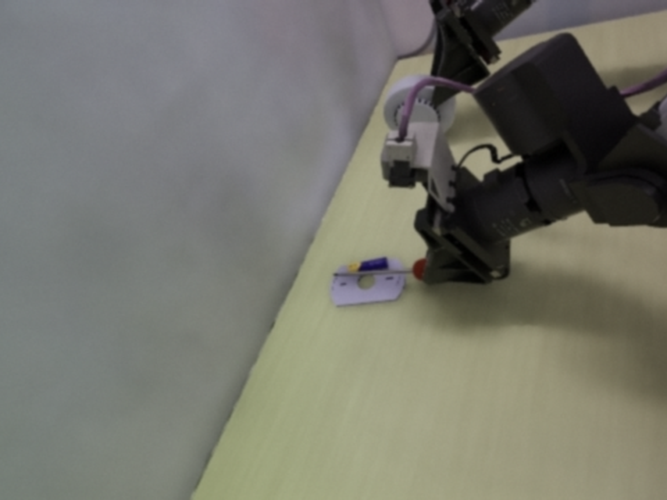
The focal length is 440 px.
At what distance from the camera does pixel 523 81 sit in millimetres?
299

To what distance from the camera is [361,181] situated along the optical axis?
26.64 inches

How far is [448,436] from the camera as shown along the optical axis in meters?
0.401

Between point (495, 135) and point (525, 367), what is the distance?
35.3 cm

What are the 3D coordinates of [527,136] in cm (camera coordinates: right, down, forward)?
(13.8, -8.1, 31.9)

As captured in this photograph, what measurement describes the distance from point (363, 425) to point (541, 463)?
156 millimetres

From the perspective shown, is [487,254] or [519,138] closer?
[519,138]

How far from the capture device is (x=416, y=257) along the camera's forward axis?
1.786 ft

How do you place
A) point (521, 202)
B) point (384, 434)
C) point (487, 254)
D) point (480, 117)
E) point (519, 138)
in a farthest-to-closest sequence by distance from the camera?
point (480, 117), point (384, 434), point (487, 254), point (521, 202), point (519, 138)

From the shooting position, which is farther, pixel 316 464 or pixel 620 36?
pixel 620 36

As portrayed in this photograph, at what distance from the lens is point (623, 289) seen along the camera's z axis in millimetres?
432

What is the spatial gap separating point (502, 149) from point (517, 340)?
11.52 inches

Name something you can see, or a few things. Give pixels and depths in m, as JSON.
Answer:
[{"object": "red black flathead screwdriver", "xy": [418, 274], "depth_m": 0.482}]

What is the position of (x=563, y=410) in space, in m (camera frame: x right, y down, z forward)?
(0.196, 0.137, 0.383)

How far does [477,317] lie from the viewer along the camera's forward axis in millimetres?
465

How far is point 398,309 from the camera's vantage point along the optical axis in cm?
50.6

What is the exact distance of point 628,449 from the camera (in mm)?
351

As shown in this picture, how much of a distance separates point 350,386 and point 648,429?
253 millimetres
